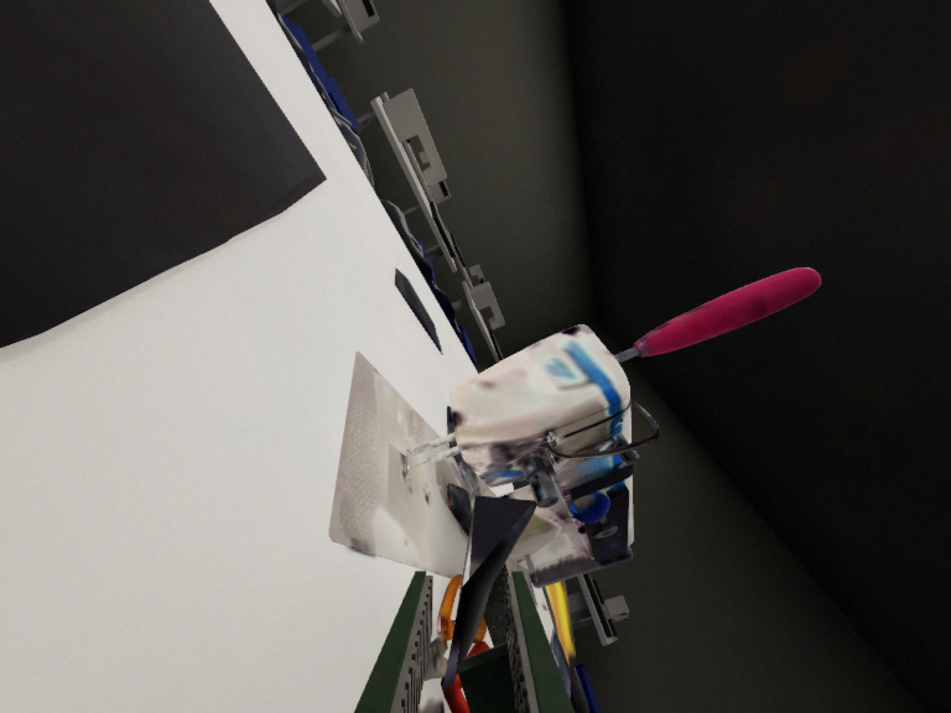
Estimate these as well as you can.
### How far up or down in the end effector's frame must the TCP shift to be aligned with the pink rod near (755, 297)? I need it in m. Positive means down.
-0.17

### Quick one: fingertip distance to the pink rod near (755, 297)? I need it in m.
0.33

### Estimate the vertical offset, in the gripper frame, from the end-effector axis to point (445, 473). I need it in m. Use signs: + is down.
0.03

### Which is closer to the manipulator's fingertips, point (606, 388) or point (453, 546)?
point (606, 388)

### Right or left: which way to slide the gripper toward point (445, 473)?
left

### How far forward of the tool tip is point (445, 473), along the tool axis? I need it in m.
0.29

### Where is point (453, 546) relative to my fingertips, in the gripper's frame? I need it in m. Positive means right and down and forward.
[-0.02, 0.09, 0.23]

